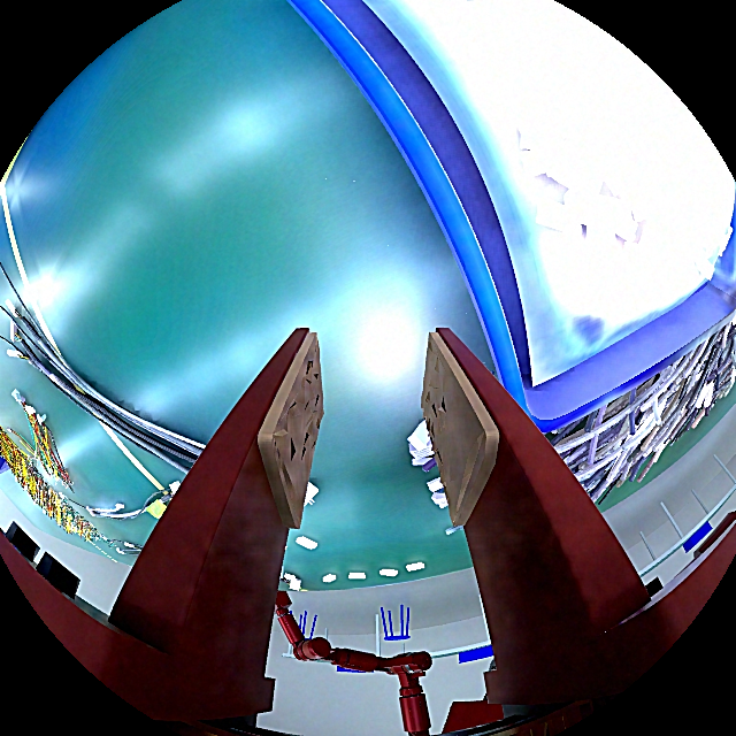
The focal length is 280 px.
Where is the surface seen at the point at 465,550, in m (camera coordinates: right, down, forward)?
(0.117, 0.219, 0.278)

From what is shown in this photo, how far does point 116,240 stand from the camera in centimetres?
11.2

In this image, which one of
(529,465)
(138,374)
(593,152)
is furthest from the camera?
(138,374)

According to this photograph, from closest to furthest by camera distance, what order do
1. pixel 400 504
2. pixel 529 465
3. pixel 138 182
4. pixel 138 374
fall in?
pixel 529 465 → pixel 138 182 → pixel 138 374 → pixel 400 504

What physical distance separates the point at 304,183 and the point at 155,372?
0.499 feet

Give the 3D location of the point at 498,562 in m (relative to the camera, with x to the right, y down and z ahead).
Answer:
(0.017, 0.026, 0.029)

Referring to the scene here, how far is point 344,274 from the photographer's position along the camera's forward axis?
0.131m

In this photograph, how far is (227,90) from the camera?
0.260ft

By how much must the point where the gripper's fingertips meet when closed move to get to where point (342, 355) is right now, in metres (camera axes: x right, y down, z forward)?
(-0.015, -0.007, 0.080)

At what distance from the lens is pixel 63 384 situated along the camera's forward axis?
0.151 metres

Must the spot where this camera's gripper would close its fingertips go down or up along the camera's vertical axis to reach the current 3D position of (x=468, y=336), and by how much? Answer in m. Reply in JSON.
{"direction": "up", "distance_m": 0.018}

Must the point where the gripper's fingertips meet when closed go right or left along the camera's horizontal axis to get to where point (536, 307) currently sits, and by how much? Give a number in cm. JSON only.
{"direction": "right", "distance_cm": 7.6}

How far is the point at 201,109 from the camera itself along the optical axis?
0.272 ft

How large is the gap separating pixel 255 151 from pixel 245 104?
0.096 ft

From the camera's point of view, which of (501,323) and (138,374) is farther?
(138,374)

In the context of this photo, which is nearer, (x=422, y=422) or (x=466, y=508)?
(x=466, y=508)

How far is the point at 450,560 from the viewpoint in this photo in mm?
293

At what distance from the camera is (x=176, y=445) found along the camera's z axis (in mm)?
189

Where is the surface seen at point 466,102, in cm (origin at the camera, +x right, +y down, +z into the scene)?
(3.6, -9.8, 6.8)

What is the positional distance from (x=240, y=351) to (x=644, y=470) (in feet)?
1.077

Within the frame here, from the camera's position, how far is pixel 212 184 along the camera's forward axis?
0.345 feet

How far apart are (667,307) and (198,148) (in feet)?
0.987

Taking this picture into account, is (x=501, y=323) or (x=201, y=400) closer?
(x=501, y=323)

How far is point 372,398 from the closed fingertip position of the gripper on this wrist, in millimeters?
95

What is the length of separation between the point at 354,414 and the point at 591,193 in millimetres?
171

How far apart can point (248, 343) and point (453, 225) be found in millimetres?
119

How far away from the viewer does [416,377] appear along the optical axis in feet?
0.523
